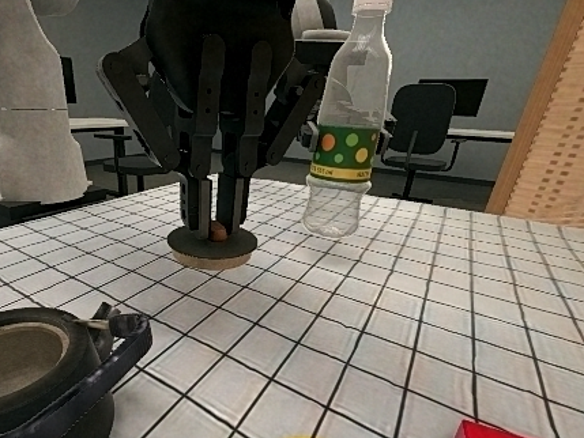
Need depth of pixel 143,408 from the camera. In cm, please.
17 cm.
camera to the clear plastic bottle at 353,95 longer than camera to the black lid at 185,248? True or false?
True.
Any idea how far the clear plastic bottle at 353,95 is from pixel 395,246 in cm?
23 cm.
whether pixel 395,246 is farther from the viewer than the black kettle at 12,386
True or false?
True.
